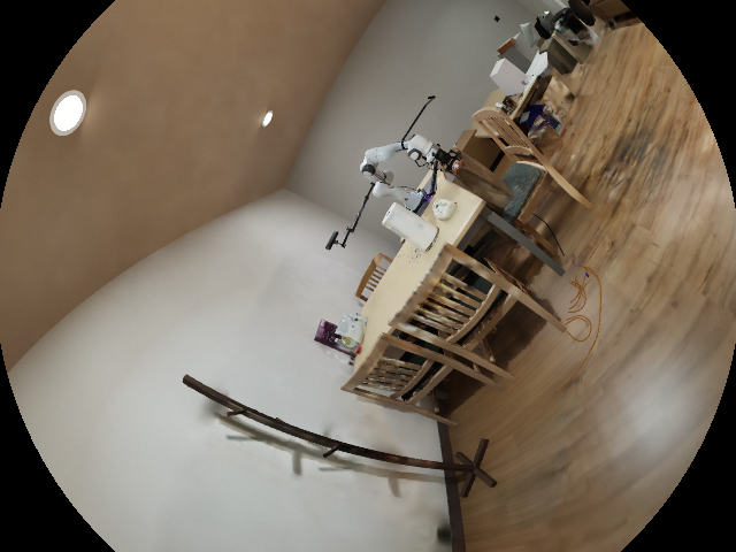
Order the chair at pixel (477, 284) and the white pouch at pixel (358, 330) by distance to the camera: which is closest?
the chair
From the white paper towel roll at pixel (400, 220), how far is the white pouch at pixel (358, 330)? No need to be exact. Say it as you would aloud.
three feet
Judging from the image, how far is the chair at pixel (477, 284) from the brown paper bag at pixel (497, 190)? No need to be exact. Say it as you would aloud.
two feet
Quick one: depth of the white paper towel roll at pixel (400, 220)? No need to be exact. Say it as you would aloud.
four feet
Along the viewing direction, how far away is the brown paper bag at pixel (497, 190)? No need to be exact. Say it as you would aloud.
four feet
